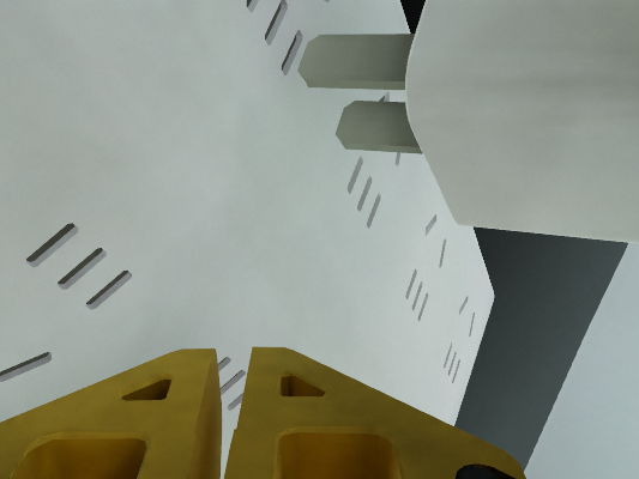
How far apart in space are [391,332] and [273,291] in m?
0.051

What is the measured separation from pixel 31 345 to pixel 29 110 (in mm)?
34

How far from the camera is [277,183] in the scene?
119 millimetres

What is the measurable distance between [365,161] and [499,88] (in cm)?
7.1

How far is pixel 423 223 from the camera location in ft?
0.592

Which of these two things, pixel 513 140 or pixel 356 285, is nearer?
pixel 513 140

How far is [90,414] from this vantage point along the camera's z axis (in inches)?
3.18

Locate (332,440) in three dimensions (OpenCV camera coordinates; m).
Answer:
(0.001, 0.019, 0.079)

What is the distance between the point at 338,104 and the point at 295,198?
0.018 metres

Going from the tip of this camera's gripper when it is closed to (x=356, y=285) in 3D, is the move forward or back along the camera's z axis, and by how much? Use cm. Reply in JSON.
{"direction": "forward", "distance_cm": 5.1}

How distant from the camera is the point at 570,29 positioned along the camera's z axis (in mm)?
74

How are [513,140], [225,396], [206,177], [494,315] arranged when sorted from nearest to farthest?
[513,140]
[206,177]
[225,396]
[494,315]

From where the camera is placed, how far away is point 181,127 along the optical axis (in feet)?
0.323

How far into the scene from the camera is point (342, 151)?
13.6cm

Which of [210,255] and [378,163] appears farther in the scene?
[378,163]

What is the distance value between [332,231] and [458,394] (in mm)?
114

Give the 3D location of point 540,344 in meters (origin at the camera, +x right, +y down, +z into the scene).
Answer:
(0.113, 0.054, 0.432)

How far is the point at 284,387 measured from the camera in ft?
0.297

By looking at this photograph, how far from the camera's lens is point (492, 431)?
1.413 feet

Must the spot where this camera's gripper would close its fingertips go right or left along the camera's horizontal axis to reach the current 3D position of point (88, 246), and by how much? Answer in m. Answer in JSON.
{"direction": "left", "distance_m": 0.018}

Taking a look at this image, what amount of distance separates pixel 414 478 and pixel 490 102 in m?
0.034

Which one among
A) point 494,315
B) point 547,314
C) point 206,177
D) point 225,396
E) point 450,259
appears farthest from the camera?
point 547,314

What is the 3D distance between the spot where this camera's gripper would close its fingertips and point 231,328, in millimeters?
28

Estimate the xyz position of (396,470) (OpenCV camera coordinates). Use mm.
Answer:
(7, 20, 74)

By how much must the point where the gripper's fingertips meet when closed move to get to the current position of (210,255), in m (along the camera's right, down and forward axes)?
(-0.005, -0.014, 0.013)

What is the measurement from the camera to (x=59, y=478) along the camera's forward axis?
0.080m

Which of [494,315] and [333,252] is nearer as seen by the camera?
[333,252]
